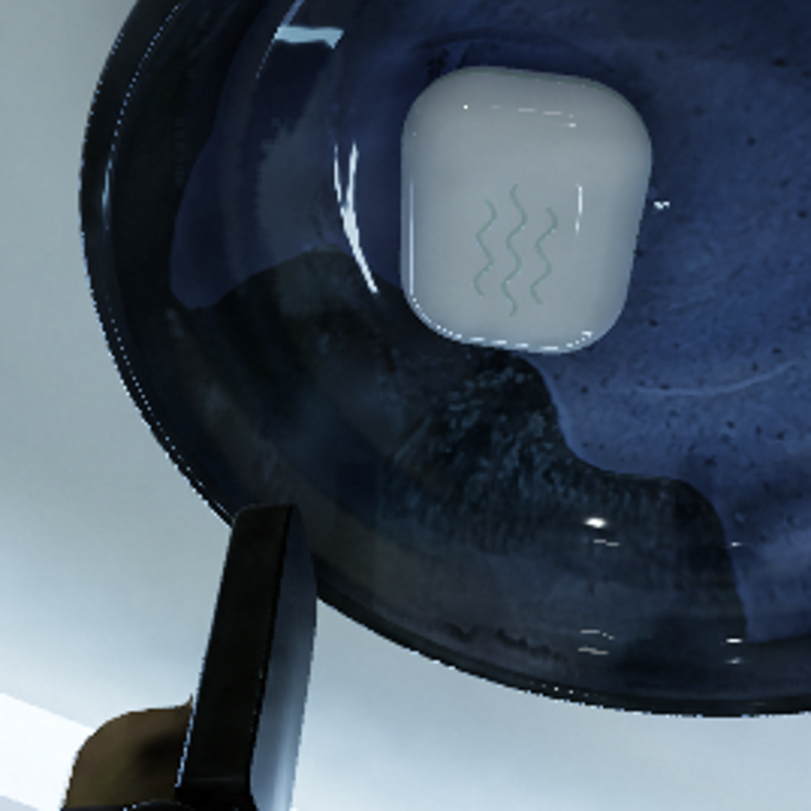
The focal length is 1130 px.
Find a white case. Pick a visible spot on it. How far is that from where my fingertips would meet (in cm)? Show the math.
Where the fingertips would meet: at (566, 509), depth ≈ 14.5 cm
White case: at (526, 182), depth ≈ 19.8 cm
Ahead = object depth − fingertip depth = 19.8 − 14.5 = 5.3 cm
Right of the fingertips ≈ -0.4 cm
Down from the fingertips ≈ -5.2 cm
Straight-line distance = √(ahead² + right² + down²) = √(5.3² + (-0.4)² + (-5.2)²) = 7.4 cm
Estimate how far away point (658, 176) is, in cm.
21.7
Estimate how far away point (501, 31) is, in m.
0.20
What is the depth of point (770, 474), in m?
0.25
